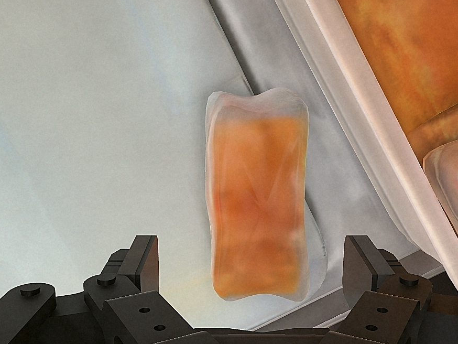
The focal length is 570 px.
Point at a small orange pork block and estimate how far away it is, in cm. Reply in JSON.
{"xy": [251, 201], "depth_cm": 24.4}
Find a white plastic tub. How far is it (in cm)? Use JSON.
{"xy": [393, 176], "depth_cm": 26.8}
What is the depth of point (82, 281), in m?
0.31
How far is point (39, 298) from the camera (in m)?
0.14
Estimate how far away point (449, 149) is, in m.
0.24
